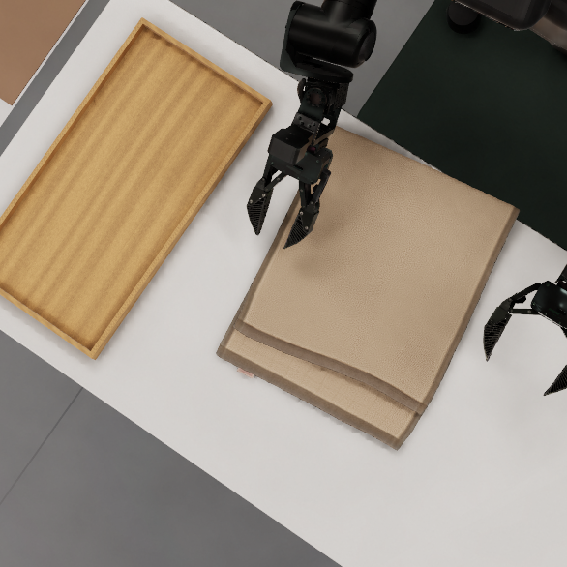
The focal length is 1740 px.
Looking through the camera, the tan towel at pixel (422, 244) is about 9 feet away.
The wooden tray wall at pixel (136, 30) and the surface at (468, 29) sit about 2 feet from each other.
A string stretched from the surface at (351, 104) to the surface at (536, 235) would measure 3 feet.
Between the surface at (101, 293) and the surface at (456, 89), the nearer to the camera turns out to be the surface at (101, 293).
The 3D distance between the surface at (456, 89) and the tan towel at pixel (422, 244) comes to 2 feet.
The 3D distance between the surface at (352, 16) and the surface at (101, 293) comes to 2 feet.
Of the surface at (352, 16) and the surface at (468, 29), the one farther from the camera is the surface at (468, 29).
